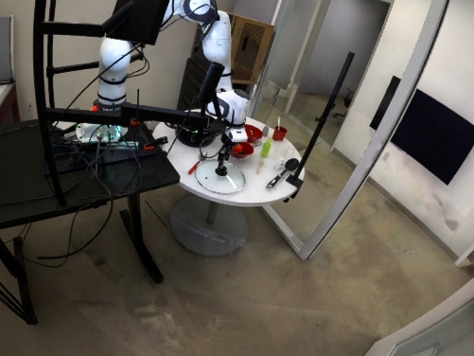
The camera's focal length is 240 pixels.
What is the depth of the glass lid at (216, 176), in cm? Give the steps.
Real size ≈ 23.9 cm
Opposite edges: (194, 172), (244, 182)
Size in the image = √((244 - 194)² + (182 - 172)²) = 51 px
Depth = focal length × real size / size in the image = 240 × 23.9 / 51 = 112.5 cm
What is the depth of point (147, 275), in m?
1.25
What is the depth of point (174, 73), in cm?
222.1
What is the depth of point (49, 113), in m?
0.41
